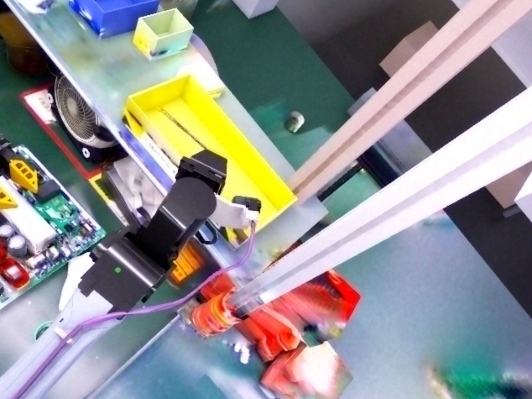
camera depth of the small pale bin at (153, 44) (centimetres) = 84.6
